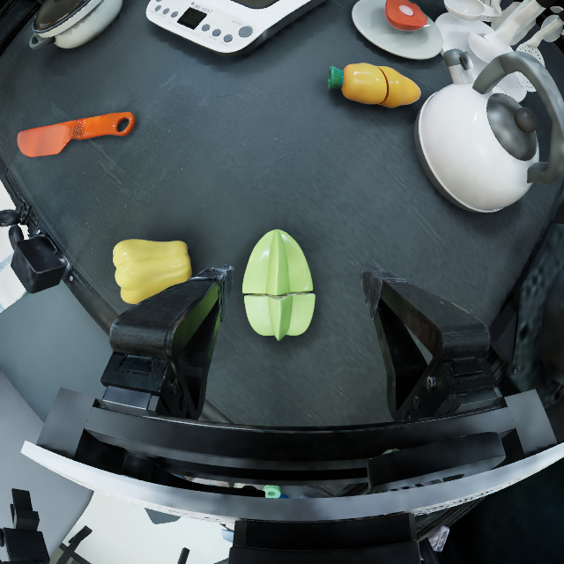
Input: Taking depth into account, what's the distance between the yellow bell pepper near (x=140, y=274) and the green toy vegetable near (x=285, y=261)? Use a full sentence.
Output: As the crow flies, the yellow bell pepper near (x=140, y=274) to the green toy vegetable near (x=285, y=261) is 0.101 metres.
Input: Estimate the camera's range to the yellow bell pepper near (x=140, y=274). Use a full sentence.
Output: The z-distance from the camera to the yellow bell pepper near (x=140, y=274) is 0.179 metres.
Input: Is the camera more than 0.093 metres away from the white rounded container near (x=492, y=182)?
Output: yes
Input: What's the distance from my viewpoint to the green toy vegetable near (x=285, y=261)? Use a full sentence.
Output: Along the camera's viewing axis, the green toy vegetable near (x=285, y=261) is 0.193 metres out.
